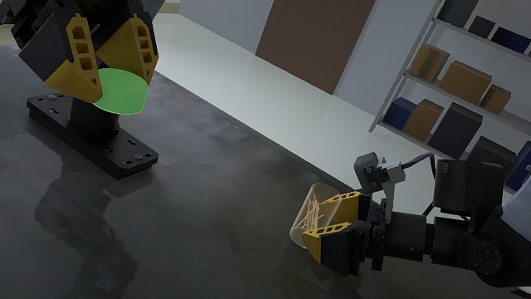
What gripper opening do I need for the green lid at <131, 99>?
a: 37 mm
b: 68 mm
-> a
Which is farther out, the toothpick container at <323, 196> or the green lid at <131, 99>?
a: the toothpick container
b: the green lid
-> a
Give the 3D distance separating the green lid at <131, 99> and the toothpick container at <323, 196>.
a: 106 mm
b: 181 mm
c: 310 mm
-> c
